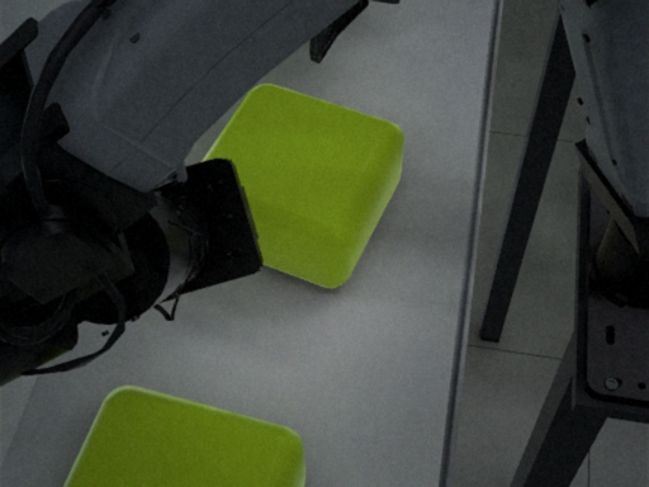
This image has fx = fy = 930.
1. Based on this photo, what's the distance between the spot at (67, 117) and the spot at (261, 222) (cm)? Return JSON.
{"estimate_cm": 31.8}
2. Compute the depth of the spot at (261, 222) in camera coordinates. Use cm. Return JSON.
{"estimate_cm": 63.3}
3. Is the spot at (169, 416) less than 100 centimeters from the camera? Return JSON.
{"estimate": true}
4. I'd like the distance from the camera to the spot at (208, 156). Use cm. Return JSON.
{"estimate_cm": 66.6}
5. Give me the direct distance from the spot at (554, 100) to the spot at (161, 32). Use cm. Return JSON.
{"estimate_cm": 111.8}
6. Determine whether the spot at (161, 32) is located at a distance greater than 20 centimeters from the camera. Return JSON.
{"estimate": true}
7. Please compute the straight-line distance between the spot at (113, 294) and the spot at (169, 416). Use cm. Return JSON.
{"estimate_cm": 18.3}
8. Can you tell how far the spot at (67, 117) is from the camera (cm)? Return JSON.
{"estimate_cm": 32.0}
